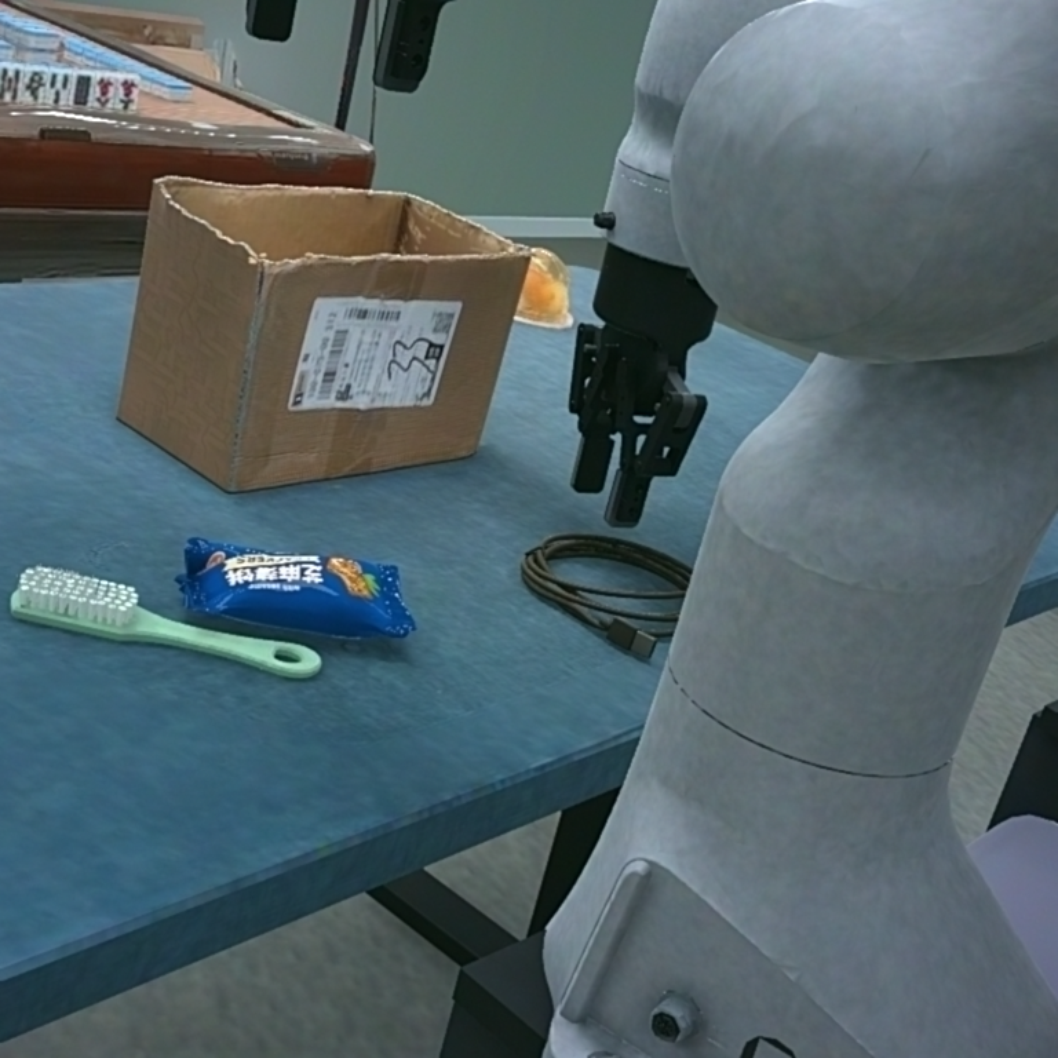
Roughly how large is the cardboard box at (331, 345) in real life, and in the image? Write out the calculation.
Actual size ≈ 25.2 cm
Endpoints: (133, 314), (498, 372)
Size in pixels = √((498 - 133)² + (372 - 314)²) = 370 px
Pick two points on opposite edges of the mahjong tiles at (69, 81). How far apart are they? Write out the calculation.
Actual size ≈ 5.3 cm
Endpoints: (67, 107), (71, 63)
Size in pixels = √((71 - 67)² + (107 - 63)²) = 44 px
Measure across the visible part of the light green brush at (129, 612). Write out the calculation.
Actual size ≈ 15.2 cm
Endpoints: (18, 588), (318, 655)
Size in pixels = √((318 - 18)² + (655 - 588)²) = 307 px
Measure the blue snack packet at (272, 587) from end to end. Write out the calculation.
Actual size ≈ 12.1 cm
Endpoints: (177, 575), (404, 605)
Size in pixels = √((404 - 177)² + (605 - 575)²) = 229 px
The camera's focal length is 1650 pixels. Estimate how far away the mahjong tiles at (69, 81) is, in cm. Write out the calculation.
Depth = focal length × actual size / size in pixels = 1650 × 5.3 / 44 = 198.8 cm
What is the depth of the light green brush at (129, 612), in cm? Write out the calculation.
Depth = focal length × actual size / size in pixels = 1650 × 15.2 / 307 = 81.7 cm
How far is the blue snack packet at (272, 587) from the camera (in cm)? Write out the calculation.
Depth = focal length × actual size / size in pixels = 1650 × 12.1 / 229 = 87.2 cm
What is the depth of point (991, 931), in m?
0.589
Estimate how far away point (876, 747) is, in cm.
55.9
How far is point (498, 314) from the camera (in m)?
1.138
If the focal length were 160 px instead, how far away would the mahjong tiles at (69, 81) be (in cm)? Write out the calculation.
Depth = focal length × actual size / size in pixels = 160 × 5.3 / 44 = 19.3 cm
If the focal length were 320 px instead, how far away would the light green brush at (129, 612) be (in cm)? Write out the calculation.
Depth = focal length × actual size / size in pixels = 320 × 15.2 / 307 = 15.8 cm
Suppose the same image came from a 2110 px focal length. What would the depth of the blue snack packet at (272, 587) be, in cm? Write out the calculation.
Depth = focal length × actual size / size in pixels = 2110 × 12.1 / 229 = 111.5 cm
